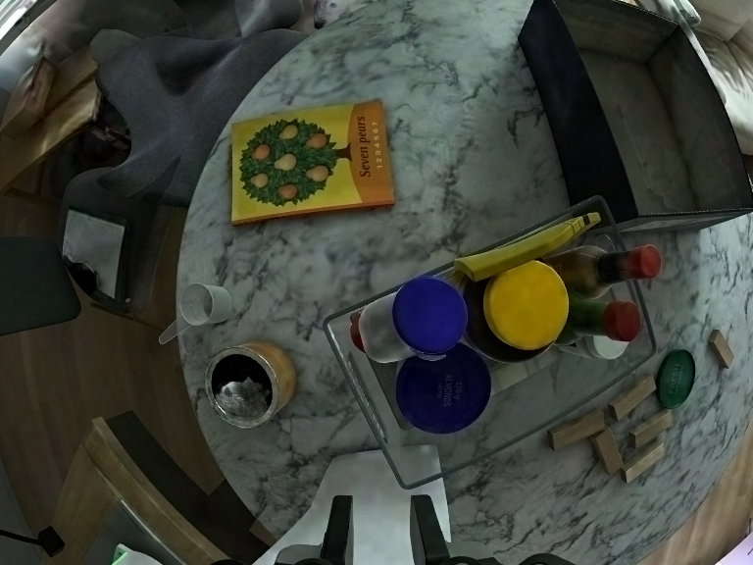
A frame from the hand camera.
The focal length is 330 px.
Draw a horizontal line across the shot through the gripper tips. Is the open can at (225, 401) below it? no
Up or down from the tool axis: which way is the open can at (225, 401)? down
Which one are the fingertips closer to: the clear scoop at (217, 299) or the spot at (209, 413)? the clear scoop
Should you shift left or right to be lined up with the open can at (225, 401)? left
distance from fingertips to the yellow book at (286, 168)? 0.360 m
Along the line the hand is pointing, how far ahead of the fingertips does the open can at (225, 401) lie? 0.208 m
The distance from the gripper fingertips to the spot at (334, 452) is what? 0.281 m
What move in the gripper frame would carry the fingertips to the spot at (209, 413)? left by 0.213 m, then down by 0.062 m, then forward by 0.267 m
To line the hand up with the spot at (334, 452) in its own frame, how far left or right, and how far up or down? left by 0.051 m, then down by 0.096 m
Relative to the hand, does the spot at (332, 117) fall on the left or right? left
